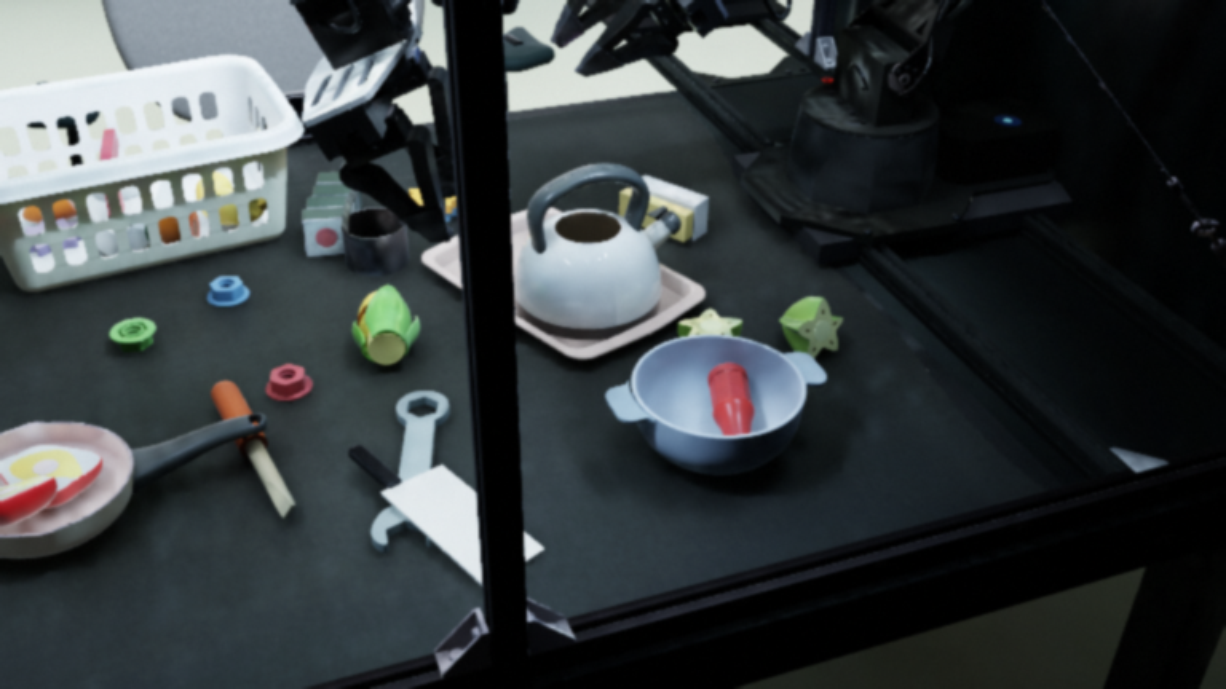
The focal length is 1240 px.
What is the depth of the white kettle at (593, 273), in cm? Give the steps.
Physical size ≈ 14.0 cm
Opposite edges: (580, 339), (615, 164)
Size in pixels = sqrt((615 - 580)^2 + (339 - 164)^2) = 178 px
Distance = focal length * physical size / size in pixels = 1240 * 14.0 / 178 = 97.5 cm
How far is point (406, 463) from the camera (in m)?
0.850
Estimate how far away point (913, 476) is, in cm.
85.8
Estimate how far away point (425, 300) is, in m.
1.036
